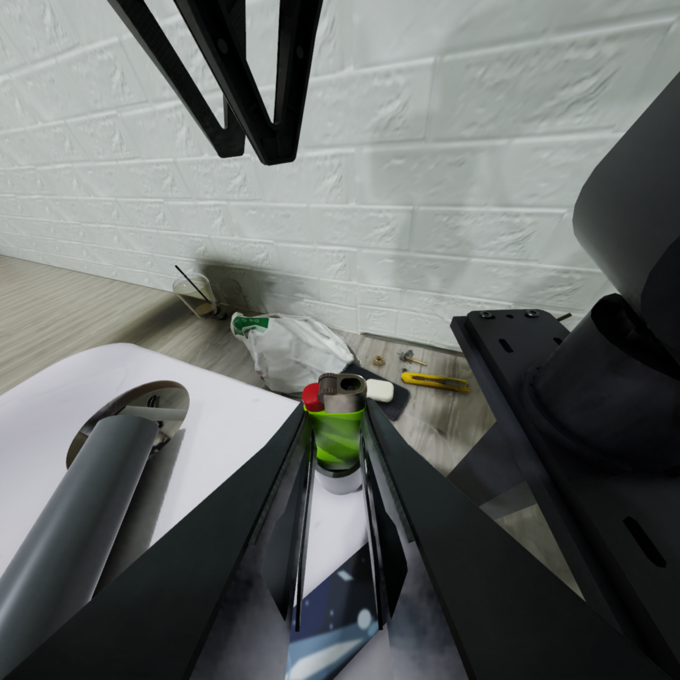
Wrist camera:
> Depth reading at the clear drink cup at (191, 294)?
Around 626 mm.
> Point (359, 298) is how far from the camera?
About 522 mm from the camera.
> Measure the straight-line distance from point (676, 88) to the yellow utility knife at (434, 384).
Around 437 mm, point to point.
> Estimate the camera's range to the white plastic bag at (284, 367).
461 mm or so.
